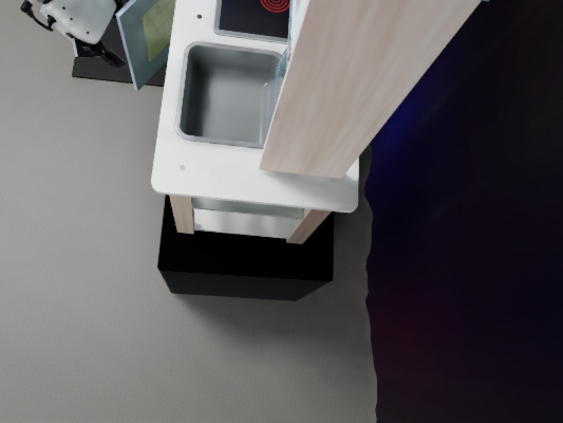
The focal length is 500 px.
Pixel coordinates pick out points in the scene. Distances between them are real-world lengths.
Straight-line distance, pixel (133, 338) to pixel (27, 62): 91.8 centimeters.
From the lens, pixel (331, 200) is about 71.1 centimeters away.
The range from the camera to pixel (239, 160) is 70.7 centimeters.
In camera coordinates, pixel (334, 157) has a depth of 64.8 centimeters.
